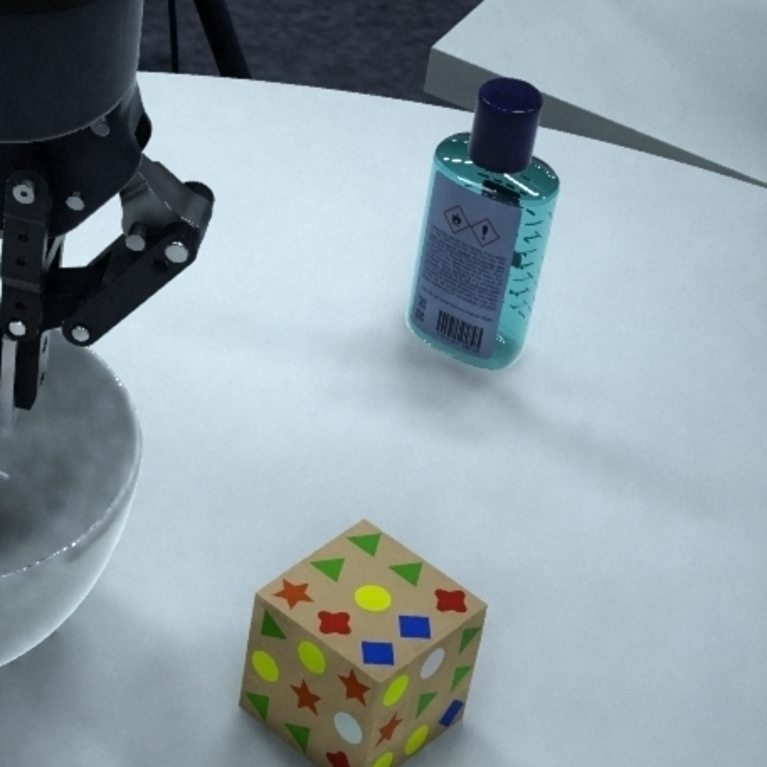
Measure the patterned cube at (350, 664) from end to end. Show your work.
Real span: about 7.4 cm
Endpoints: (290, 744), (429, 563)
Span in pixels = sqrt((429 - 290)^2 + (744 - 563)^2) = 228 px
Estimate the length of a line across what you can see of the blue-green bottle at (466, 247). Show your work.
Real span: about 4.8 cm
Endpoints: (419, 237), (543, 265)
Span in pixels = sqrt((543 - 419)^2 + (265 - 237)^2) = 127 px
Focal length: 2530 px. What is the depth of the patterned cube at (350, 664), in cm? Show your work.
Depth = focal length * real span / span in pixels = 2530 * 7.4 / 228 = 82.1 cm
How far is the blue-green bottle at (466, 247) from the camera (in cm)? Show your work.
Depth = focal length * real span / span in pixels = 2530 * 4.8 / 127 = 95.6 cm
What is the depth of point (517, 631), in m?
0.877
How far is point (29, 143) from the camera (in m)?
0.702
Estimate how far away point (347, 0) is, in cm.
255.2
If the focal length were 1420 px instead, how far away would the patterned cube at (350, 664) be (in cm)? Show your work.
Depth = focal length * real span / span in pixels = 1420 * 7.4 / 228 = 46.1 cm
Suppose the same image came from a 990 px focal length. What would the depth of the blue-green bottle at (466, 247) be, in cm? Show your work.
Depth = focal length * real span / span in pixels = 990 * 4.8 / 127 = 37.4 cm
